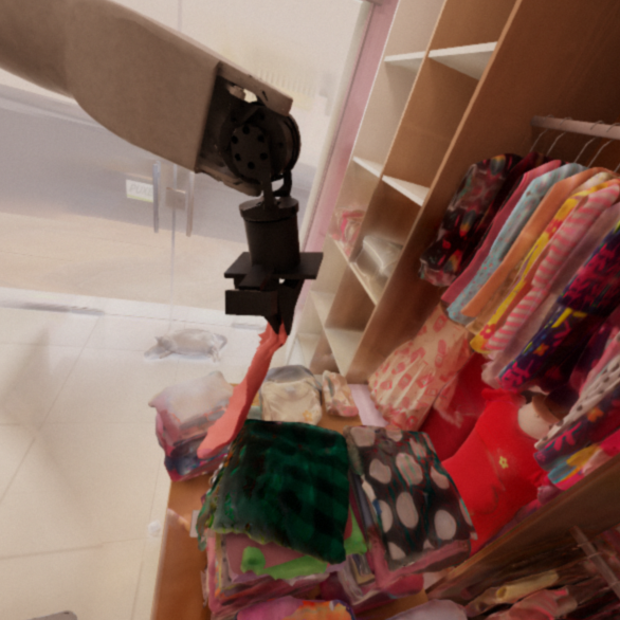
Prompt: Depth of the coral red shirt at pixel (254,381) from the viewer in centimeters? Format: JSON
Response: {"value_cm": 37.7}

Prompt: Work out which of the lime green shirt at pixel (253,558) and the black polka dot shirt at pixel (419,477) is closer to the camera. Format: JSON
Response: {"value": "lime green shirt"}

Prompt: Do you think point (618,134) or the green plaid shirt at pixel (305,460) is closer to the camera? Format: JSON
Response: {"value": "green plaid shirt at pixel (305,460)"}

